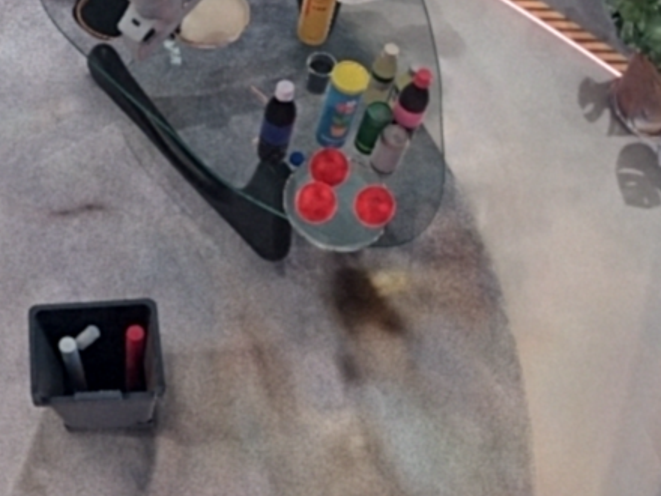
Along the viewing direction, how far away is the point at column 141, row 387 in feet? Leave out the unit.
5.2
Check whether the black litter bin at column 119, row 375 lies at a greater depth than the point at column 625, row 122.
no
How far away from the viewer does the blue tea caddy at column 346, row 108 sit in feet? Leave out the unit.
4.7
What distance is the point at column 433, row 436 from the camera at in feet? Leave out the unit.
5.7
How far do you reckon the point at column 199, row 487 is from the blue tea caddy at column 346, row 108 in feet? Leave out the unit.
2.8
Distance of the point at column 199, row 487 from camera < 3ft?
no
